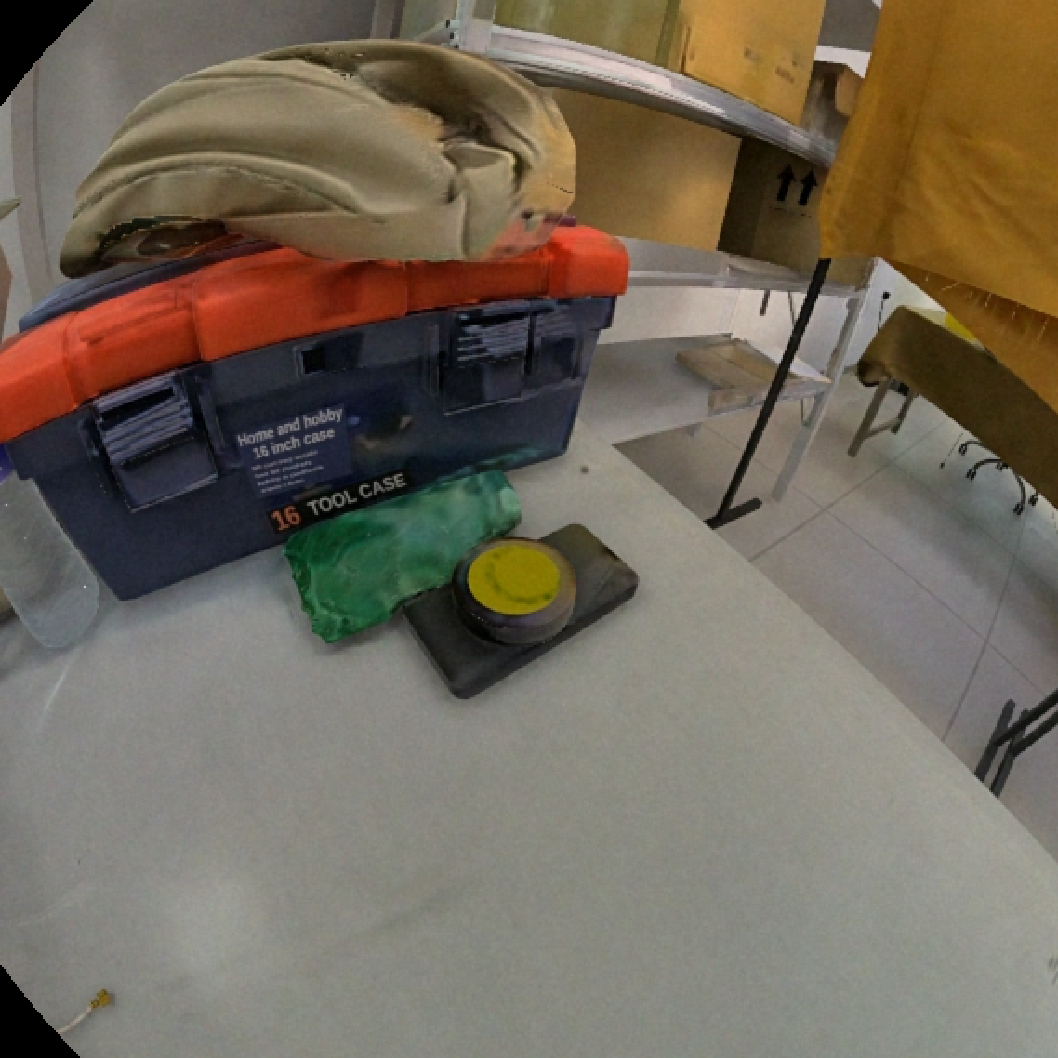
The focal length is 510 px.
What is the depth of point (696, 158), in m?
0.695
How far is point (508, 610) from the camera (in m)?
0.246
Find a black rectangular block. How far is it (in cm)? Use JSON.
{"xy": [463, 659], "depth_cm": 24.1}
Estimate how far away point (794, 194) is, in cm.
89.2
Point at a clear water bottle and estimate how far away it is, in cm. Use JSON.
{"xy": [26, 545], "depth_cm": 15.1}
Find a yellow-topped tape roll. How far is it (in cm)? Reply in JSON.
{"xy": [532, 582], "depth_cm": 26.2}
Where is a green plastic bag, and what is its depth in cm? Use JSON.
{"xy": [424, 543], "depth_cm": 28.0}
